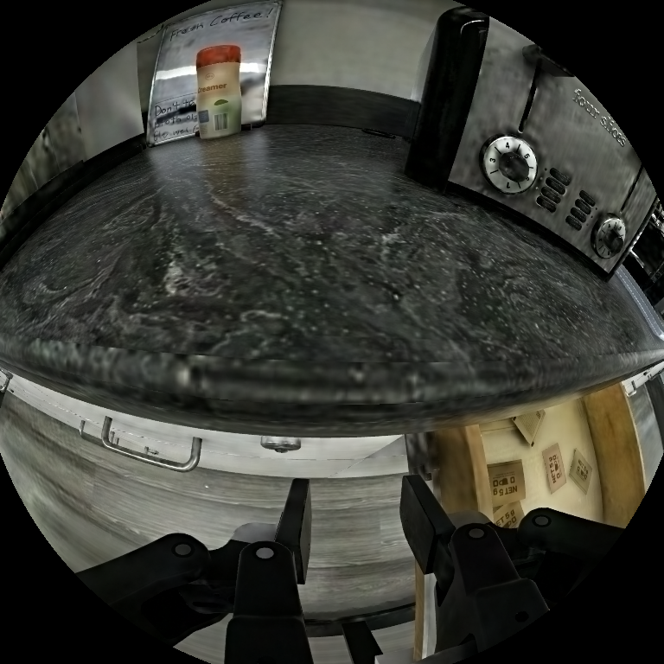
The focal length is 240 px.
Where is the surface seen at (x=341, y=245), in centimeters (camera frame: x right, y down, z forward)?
(0.4, -3.5, 9.5)

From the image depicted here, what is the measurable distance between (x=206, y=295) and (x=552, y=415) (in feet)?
1.257

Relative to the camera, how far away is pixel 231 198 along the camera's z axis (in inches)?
4.66

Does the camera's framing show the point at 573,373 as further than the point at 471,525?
Yes

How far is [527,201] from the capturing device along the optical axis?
13.5 cm

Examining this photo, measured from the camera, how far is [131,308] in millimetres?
66

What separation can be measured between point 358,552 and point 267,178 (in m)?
1.001

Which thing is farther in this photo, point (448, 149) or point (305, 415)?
point (448, 149)

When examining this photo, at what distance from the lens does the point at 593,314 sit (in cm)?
10.0

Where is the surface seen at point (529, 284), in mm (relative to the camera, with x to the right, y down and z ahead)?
(108, -26, 101)

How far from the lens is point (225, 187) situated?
0.130 meters

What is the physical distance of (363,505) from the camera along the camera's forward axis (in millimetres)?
715

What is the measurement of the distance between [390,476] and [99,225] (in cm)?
99.7

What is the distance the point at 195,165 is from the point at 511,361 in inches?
10.99

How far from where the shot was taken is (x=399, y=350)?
0.219ft

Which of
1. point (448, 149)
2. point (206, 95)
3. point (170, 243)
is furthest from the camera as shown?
point (206, 95)

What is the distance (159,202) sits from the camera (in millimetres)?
118
